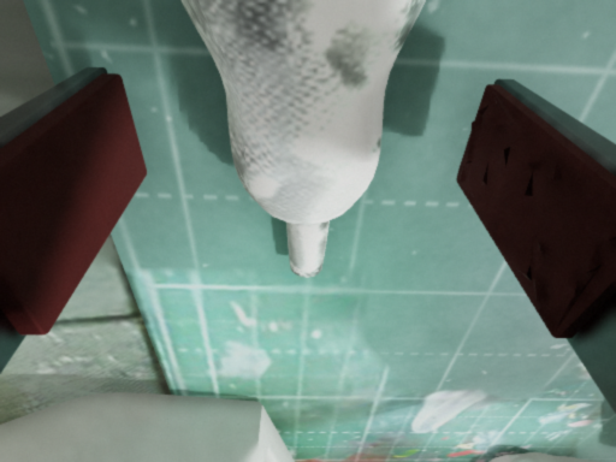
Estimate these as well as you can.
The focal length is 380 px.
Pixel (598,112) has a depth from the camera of 90mm.
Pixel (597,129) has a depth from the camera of 93mm.
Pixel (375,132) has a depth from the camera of 73mm.
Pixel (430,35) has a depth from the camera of 79mm.
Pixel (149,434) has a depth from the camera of 156mm.
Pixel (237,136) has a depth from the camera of 72mm.
